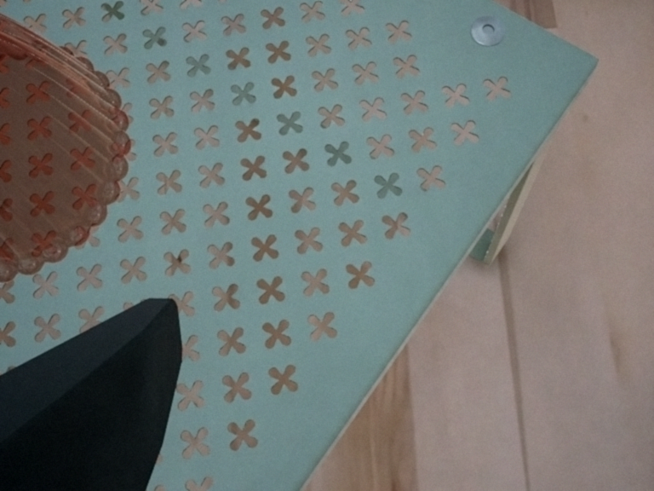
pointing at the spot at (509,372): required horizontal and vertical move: 2in right and 5in down should do it.
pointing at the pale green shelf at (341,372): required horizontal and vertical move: 1in left and 2in down should do it.
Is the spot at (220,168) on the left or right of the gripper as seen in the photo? Left, that's it.
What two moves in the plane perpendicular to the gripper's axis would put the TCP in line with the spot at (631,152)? Move the gripper 4in right and 2in down.
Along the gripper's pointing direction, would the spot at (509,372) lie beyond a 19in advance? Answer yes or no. no
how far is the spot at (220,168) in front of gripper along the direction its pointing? About 10in along the axis.
